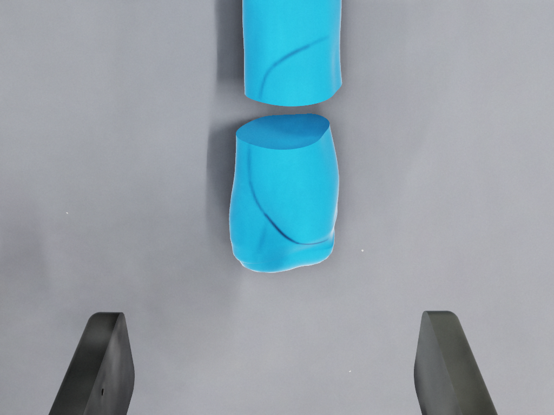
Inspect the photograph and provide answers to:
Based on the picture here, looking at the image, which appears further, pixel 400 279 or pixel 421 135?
pixel 400 279

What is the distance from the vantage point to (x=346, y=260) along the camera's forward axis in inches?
7.71

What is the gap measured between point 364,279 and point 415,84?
0.072 meters

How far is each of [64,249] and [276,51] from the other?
0.107 metres

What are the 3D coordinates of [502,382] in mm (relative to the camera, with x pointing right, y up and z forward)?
(92, -71, 227)

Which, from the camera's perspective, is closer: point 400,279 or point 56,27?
point 56,27

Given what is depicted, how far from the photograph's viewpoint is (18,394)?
0.230m

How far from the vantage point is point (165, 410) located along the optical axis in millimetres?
235

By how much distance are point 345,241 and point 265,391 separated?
0.260 ft

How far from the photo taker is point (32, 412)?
0.235 m

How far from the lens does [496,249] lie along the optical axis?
19.4cm

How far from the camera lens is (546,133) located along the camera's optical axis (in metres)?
0.172

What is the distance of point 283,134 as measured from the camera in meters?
0.155

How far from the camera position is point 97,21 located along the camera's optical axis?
15.4 cm

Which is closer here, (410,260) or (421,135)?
(421,135)

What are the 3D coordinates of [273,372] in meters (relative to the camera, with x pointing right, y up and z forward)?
(-0.001, -0.066, 0.224)

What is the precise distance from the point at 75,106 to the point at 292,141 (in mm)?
68
